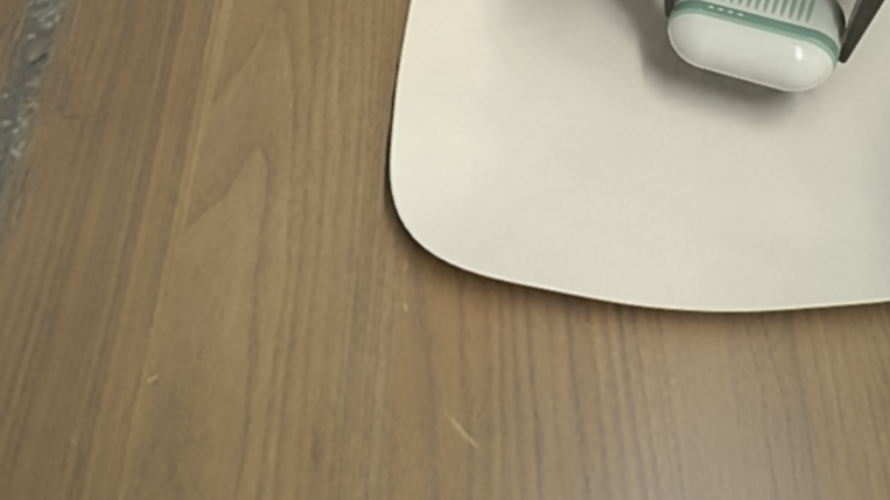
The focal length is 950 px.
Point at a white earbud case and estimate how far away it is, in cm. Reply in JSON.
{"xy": [770, 51], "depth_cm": 32.7}
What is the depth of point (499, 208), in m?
0.33
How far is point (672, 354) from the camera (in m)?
0.32
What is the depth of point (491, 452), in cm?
30.1
